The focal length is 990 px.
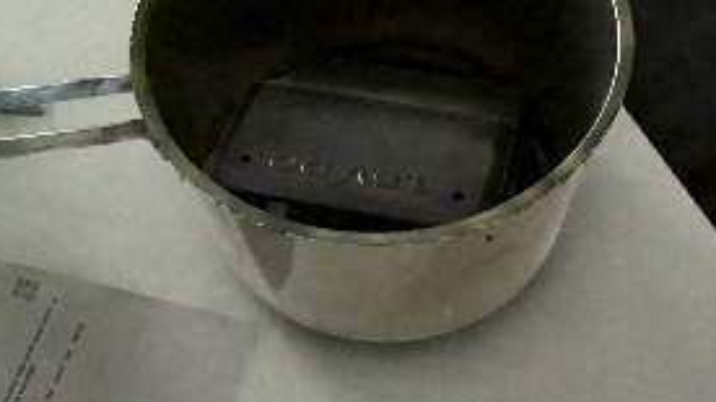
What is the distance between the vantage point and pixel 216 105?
1.399ft

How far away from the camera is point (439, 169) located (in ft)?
1.122

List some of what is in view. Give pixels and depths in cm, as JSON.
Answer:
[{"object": "steel pot", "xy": [408, 1], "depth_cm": 44.4}, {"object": "dark grey box", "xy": [455, 156], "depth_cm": 34.8}]

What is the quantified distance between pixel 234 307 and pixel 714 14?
0.499 m

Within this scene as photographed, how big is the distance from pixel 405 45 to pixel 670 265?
156mm

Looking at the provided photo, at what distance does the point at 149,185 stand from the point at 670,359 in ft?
0.764

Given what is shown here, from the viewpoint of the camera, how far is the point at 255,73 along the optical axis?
17.55 inches

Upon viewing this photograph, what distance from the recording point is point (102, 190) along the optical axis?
0.442m

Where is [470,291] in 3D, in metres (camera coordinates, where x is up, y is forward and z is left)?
(-0.033, 0.359, -0.041)

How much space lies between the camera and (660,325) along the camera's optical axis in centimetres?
39.4

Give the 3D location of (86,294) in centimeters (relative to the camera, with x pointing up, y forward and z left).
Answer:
(-3.9, 41.3, 11.3)

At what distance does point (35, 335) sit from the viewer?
40.4 cm

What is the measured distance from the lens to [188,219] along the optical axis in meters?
0.432

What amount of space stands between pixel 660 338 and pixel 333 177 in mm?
152

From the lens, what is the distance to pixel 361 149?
13.75 inches
